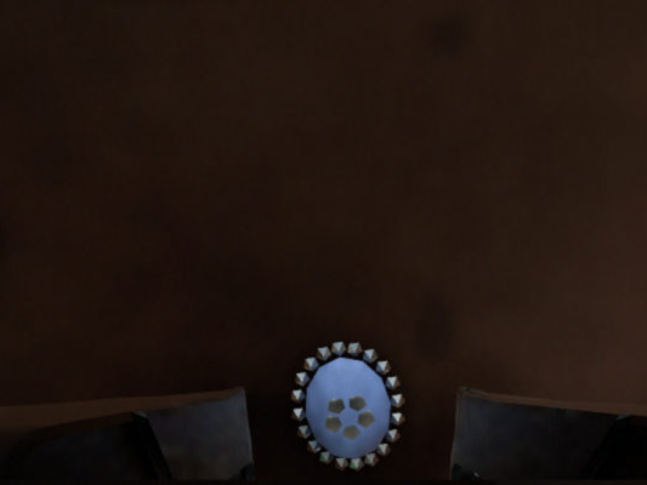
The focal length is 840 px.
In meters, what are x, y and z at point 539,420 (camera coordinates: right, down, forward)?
(0.018, 0.015, 0.072)

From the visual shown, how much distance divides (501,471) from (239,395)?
31 millimetres

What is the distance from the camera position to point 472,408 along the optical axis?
9.7cm

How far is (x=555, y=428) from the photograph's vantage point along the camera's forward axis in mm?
68

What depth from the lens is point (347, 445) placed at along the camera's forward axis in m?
0.118

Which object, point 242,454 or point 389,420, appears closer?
point 242,454

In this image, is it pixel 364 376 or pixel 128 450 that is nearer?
pixel 128 450

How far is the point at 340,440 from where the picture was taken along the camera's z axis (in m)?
0.117

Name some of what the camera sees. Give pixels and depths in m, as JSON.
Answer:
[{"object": "blue oval cameo pendant", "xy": [356, 397], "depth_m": 0.115}]

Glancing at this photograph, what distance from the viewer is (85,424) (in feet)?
0.159

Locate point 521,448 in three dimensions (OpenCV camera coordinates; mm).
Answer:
(18, 19, 77)

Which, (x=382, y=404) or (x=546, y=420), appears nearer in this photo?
(x=546, y=420)

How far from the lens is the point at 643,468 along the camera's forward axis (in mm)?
55

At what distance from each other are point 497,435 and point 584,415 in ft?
0.082

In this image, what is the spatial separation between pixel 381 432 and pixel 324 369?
0.040ft

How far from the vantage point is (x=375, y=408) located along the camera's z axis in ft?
0.381

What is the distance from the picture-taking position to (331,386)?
11.5 cm

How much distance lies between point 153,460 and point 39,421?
15 mm
